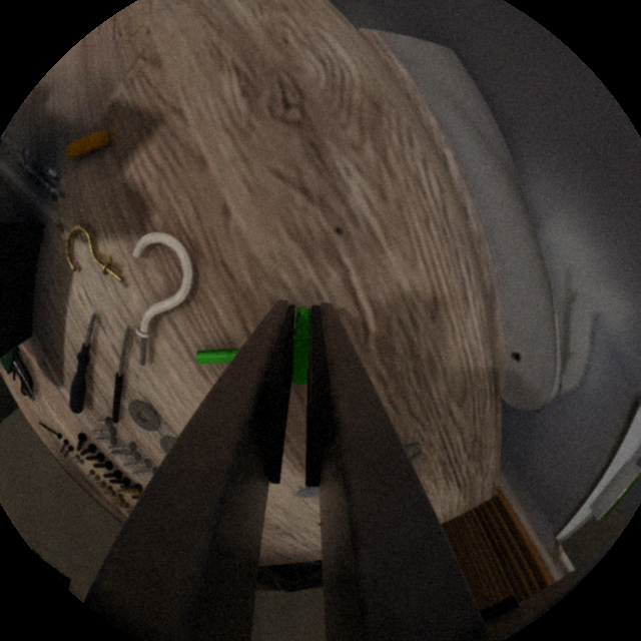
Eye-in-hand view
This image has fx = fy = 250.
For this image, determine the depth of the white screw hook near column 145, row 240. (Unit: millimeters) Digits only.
90
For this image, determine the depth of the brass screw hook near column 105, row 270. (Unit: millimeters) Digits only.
94
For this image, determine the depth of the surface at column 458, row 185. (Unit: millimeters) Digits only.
91
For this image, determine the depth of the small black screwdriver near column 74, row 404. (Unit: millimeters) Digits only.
108
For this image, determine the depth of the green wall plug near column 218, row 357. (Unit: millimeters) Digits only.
107
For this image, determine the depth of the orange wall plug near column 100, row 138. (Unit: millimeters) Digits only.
69
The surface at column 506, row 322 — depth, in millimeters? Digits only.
106
